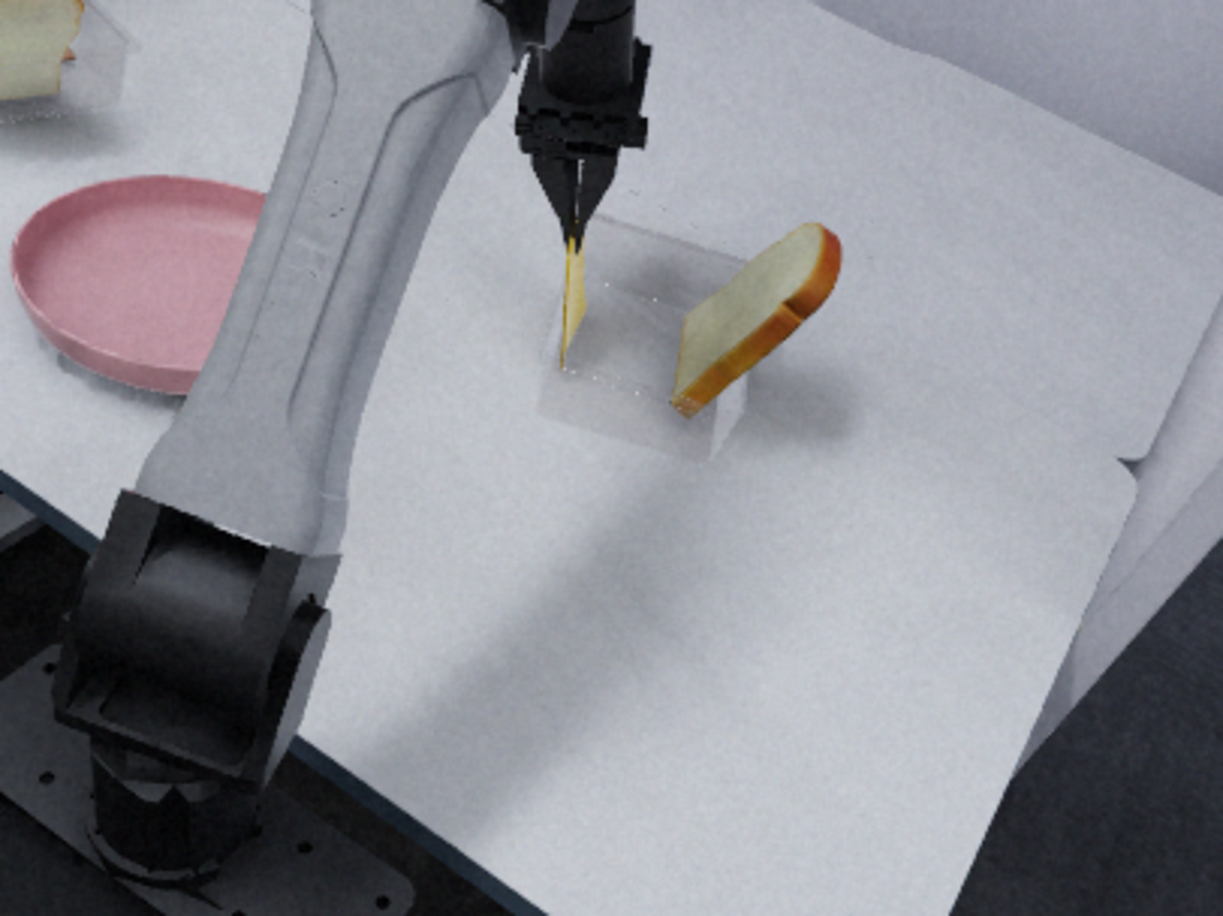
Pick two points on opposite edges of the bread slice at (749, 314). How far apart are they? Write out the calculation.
Real size ≈ 13.9 cm
Opposite edges: (675, 378), (840, 239)
Size in pixels = sqrt((840 - 675)^2 + (378 - 239)^2) = 216 px
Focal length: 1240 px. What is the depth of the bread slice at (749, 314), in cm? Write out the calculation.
Depth = focal length * real size / size in pixels = 1240 * 13.9 / 216 = 79.8 cm
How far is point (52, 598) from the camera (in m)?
1.54
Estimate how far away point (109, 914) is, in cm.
48.4
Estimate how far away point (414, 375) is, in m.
0.81
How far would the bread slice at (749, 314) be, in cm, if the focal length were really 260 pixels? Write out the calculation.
Depth = focal length * real size / size in pixels = 260 * 13.9 / 216 = 16.7 cm
